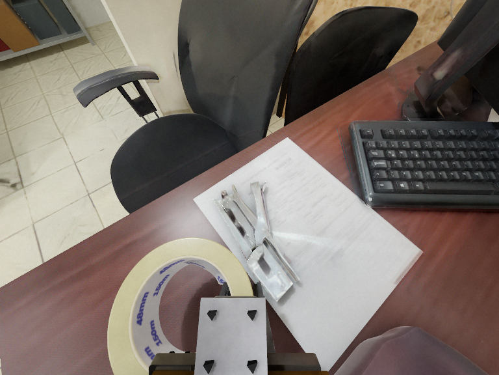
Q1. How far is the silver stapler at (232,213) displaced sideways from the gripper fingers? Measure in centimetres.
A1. left 2.0

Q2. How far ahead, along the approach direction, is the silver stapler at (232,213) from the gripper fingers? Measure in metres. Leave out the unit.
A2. 0.113

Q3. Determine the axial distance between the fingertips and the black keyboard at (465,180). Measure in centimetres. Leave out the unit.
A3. 13.0

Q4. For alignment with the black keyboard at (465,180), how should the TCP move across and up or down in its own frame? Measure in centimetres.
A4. right 35.7 / up 10.6

